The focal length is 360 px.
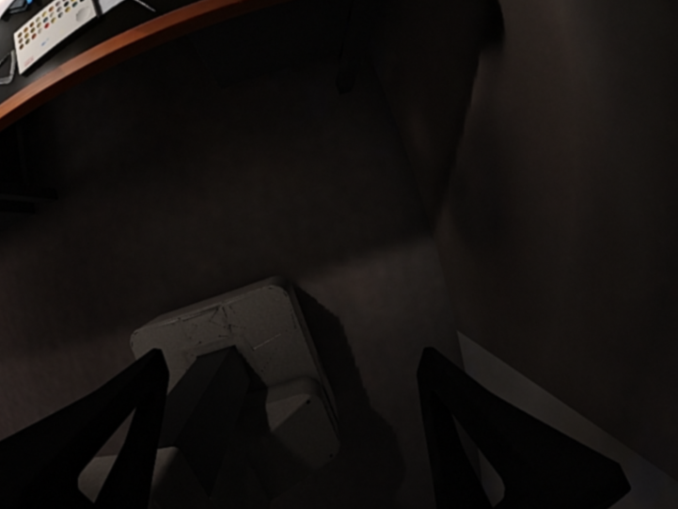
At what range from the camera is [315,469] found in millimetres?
834

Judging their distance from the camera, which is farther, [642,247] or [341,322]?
[341,322]

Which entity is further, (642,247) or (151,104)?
(151,104)

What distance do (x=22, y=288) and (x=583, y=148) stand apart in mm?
1795

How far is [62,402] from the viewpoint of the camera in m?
1.13

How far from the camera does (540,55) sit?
0.43 m

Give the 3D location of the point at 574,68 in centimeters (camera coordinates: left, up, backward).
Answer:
(-32.7, 24.3, -37.8)

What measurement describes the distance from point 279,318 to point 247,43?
0.69 metres

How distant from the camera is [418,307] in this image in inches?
48.73

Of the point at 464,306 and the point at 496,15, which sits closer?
the point at 496,15

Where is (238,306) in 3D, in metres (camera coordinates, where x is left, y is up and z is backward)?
(0.266, -0.140, -0.935)

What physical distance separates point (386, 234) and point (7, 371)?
1754mm

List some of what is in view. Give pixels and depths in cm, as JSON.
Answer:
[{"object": "white color palette", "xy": [81, 4], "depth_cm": 33.5}]

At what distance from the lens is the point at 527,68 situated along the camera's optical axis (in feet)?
1.55

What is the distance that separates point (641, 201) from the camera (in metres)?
0.35

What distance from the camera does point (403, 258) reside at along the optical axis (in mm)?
1219

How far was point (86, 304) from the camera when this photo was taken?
44.06 inches

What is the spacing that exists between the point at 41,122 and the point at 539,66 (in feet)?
5.34
